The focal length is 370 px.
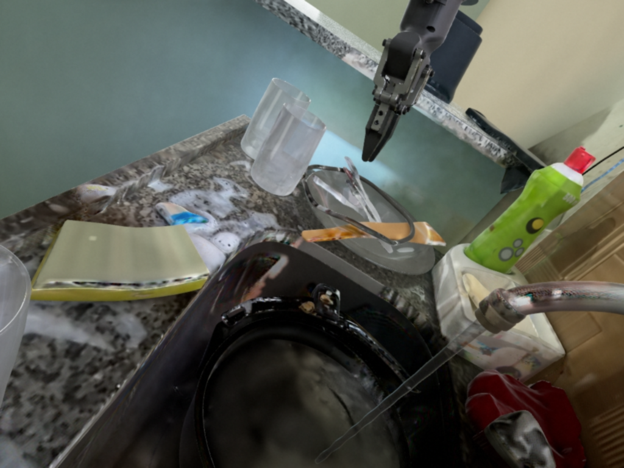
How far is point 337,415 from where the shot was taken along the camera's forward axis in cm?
38.5

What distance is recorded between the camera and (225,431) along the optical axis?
31.4 centimetres

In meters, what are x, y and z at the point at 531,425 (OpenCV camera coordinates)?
(0.182, 0.159, 0.304)

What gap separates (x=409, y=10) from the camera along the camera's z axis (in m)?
0.362

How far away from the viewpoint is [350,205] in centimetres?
58.8

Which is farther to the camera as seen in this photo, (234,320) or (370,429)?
(370,429)

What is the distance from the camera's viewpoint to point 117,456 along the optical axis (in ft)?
1.043

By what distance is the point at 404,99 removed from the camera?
37.5cm

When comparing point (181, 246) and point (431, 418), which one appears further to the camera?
point (431, 418)

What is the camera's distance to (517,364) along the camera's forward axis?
44.8 centimetres

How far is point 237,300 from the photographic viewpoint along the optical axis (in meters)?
0.516

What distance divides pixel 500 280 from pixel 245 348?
0.386 meters

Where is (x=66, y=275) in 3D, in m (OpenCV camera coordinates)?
(-0.166, 0.028, 0.247)

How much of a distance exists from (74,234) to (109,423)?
5.71 inches

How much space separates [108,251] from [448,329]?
1.276 feet

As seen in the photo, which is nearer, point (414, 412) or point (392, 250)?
point (414, 412)

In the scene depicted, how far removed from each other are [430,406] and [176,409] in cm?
28.1

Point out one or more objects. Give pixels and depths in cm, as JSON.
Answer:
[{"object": "sponge", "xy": [69, 274], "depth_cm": 24.8}, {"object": "frosted glass", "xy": [273, 155], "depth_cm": 49.3}, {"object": "green detergent bottle", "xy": [538, 207], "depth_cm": 50.6}, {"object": "tap", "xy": [591, 295], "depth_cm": 19.2}]
